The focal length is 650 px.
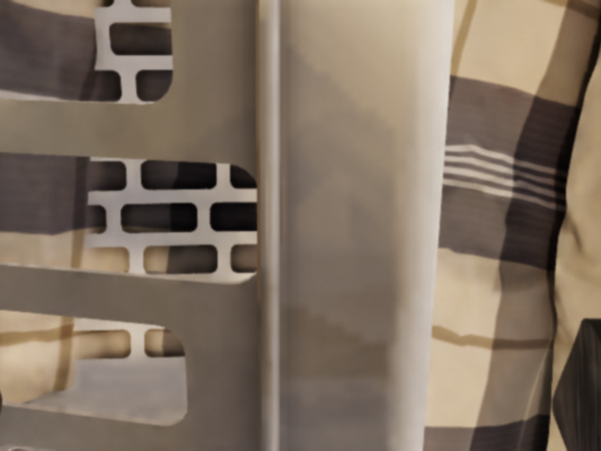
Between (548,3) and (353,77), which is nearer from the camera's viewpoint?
(353,77)

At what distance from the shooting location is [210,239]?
0.503 meters

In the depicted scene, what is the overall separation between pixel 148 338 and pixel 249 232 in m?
0.118

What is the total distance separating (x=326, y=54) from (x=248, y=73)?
28 millimetres

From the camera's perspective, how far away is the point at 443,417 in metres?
0.583

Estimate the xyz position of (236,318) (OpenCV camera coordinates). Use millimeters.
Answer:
(-12, 18, 125)

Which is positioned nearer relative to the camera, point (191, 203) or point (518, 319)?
point (191, 203)

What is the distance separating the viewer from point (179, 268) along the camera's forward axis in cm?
51.4

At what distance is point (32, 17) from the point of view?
42.8 centimetres

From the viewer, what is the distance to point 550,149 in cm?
58.7

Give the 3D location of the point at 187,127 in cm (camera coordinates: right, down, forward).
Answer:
(-2.0, -1.8, 11.7)

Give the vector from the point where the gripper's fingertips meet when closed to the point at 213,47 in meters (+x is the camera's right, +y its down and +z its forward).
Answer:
(-0.011, -0.042, 0.007)

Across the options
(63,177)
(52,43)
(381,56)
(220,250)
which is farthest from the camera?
(220,250)

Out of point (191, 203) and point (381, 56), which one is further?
point (191, 203)

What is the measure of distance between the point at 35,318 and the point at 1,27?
204mm

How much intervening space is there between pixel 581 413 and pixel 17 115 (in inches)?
4.26

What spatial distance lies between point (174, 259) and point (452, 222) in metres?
0.245

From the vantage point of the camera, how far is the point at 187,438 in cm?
13.6

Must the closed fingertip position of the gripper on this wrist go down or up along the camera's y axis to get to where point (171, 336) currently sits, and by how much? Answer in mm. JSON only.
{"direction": "down", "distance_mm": 77}

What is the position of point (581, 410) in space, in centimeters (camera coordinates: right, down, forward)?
(3.8, 2.5, 8.8)

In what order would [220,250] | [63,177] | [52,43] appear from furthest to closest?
[220,250] > [63,177] > [52,43]

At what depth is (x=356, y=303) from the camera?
0.097m

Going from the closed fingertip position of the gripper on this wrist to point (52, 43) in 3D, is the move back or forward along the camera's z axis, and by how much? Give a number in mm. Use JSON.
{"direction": "forward", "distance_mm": 328}

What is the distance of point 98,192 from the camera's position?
0.485m

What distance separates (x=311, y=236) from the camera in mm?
94

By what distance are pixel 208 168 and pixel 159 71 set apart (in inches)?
3.16

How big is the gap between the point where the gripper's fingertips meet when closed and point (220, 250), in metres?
0.404
